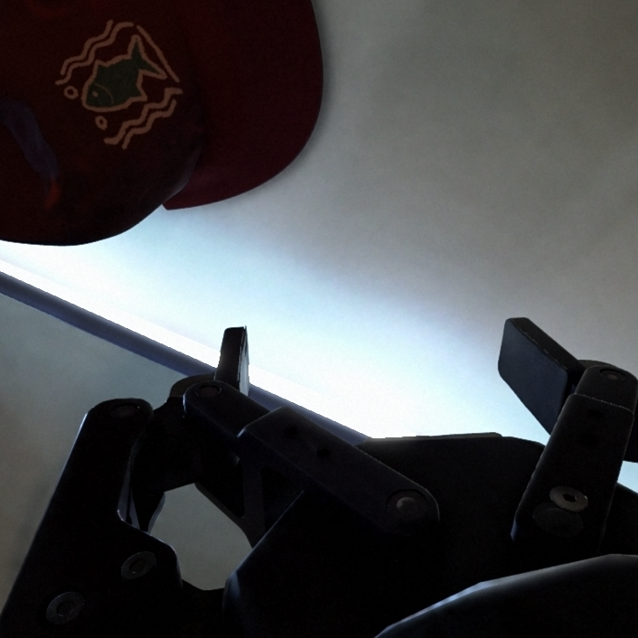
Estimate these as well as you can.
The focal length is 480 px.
further back: the surface at (578, 379) or the surface at (89, 600): the surface at (578, 379)
the surface at (230, 141) z-depth: 12 inches
depth separation the surface at (9, 555) to the surface at (185, 202): 5 inches
depth of the surface at (491, 484): 3 inches
the surface at (83, 537) distance to camera: 3 inches
the surface at (9, 555)–the surface at (89, 600) distance: 8 inches
